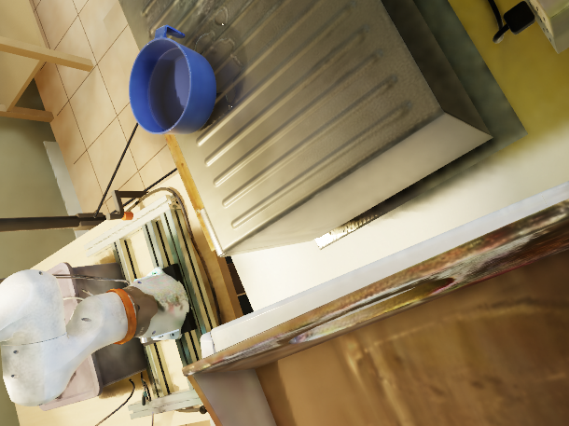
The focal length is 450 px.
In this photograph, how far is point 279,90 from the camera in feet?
1.589

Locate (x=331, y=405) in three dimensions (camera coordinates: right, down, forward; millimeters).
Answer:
(42, 174, 396)

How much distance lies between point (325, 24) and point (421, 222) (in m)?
0.331

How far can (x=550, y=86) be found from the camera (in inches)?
21.98

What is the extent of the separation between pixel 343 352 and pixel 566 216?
21.6cm

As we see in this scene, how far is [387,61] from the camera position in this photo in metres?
0.414

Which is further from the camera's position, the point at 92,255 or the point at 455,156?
the point at 92,255

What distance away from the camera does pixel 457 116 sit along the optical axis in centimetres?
43.5

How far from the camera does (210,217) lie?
551mm

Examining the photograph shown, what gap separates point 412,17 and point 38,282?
2.487 feet

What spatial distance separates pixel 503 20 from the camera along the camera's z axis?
58.7cm

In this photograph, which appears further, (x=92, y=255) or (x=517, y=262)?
(x=92, y=255)

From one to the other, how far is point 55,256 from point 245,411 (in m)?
1.310

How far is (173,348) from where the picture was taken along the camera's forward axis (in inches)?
47.48

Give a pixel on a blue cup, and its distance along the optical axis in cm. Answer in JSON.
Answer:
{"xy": [167, 73], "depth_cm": 54.8}

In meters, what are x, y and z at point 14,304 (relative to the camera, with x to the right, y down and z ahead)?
(-0.478, 0.162, 0.796)

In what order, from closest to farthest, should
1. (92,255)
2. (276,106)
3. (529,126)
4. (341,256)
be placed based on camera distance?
(276,106)
(529,126)
(341,256)
(92,255)

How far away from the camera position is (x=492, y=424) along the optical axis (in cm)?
31.9
